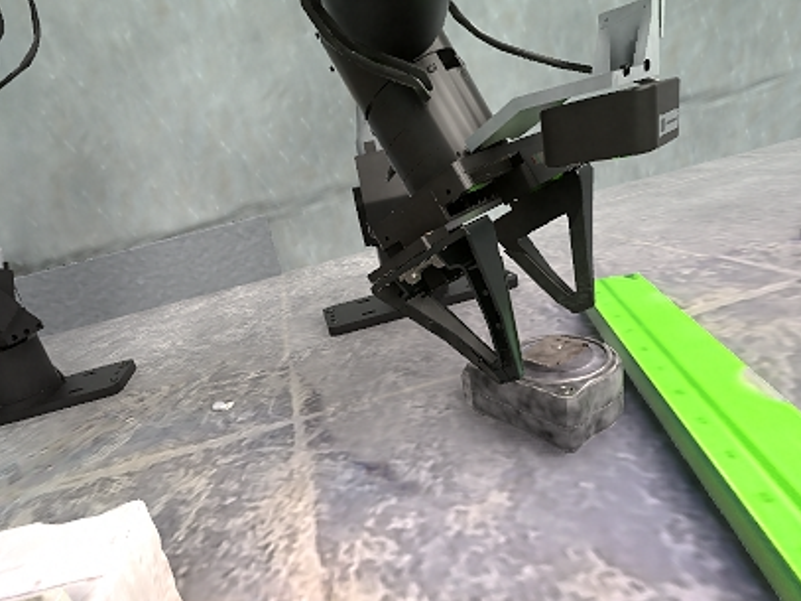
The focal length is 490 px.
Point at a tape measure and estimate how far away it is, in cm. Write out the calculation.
Position in the image: (571, 369)
Opposite edges: (523, 432), (567, 335)
Size in the image = sqrt((567 - 523)^2 + (432 - 335)^2) = 107 px
Real size ≈ 6.1 cm
Depth = focal length * real size / size in the image = 490 * 6.1 / 107 = 27.9 cm
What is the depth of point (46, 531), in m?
0.160
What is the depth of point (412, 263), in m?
0.223
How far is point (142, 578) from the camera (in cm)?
15.3
